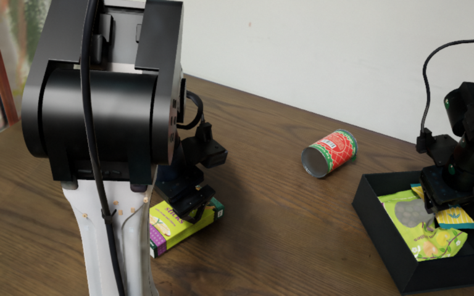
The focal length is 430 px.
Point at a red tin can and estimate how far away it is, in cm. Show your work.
Position in the image: (329, 152)
Edges: (303, 166), (356, 140)
Size in the image = sqrt((356 - 303)^2 + (166 - 140)^2) = 59 px
Physical size ≈ 12.1 cm
Distance from the camera = focal length * physical size / size in the image = 430 * 12.1 / 59 = 88.2 cm
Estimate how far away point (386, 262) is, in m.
0.71
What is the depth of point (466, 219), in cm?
73.3
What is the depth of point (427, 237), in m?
0.74
